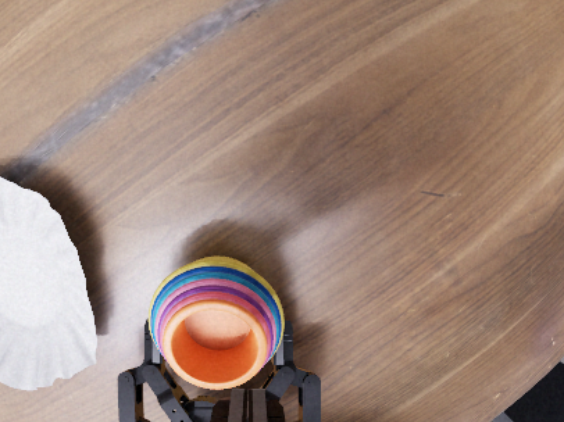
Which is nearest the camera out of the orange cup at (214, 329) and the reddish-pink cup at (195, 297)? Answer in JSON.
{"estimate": "reddish-pink cup"}
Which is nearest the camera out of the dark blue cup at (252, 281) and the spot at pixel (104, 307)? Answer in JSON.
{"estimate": "dark blue cup at (252, 281)"}
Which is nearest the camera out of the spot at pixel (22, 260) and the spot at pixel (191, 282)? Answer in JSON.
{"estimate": "spot at pixel (191, 282)"}
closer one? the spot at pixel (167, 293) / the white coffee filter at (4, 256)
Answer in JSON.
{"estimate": "spot at pixel (167, 293)"}
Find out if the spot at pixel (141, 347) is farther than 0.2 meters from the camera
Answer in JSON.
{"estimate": true}
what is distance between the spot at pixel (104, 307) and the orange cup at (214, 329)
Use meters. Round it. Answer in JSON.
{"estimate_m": 0.10}
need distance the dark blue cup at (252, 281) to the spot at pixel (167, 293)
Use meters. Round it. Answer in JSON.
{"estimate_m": 0.05}
